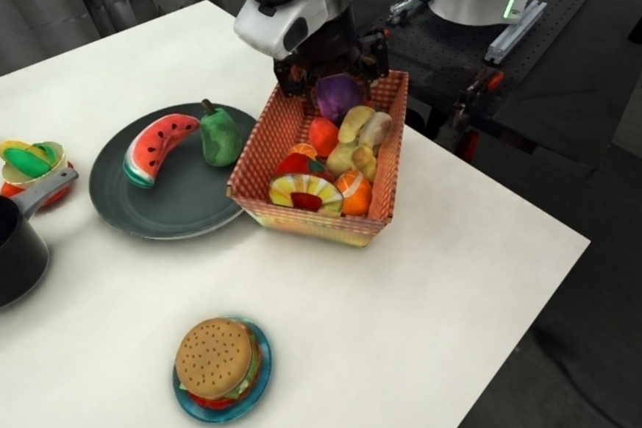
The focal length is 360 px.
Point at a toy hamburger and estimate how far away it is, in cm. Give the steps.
Position in the image: (217, 358)
Edges: (181, 341), (245, 373)
Size in the image = √((245 − 181)² + (373 − 341)²) = 72 px
Physical size ≈ 6.6 cm
Depth = focal length × physical size / size in the image = 360 × 6.6 / 72 = 33.0 cm
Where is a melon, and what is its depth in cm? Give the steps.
Position in the image: (165, 137)
Edges: (129, 180), (182, 114)
Size in the image = √((182 − 129)² + (180 − 114)²) = 85 px
Physical size ≈ 12.1 cm
Depth = focal length × physical size / size in the image = 360 × 12.1 / 85 = 51.2 cm
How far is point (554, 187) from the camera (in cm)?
146.8
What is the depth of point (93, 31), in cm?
116.5
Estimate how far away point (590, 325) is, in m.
1.131
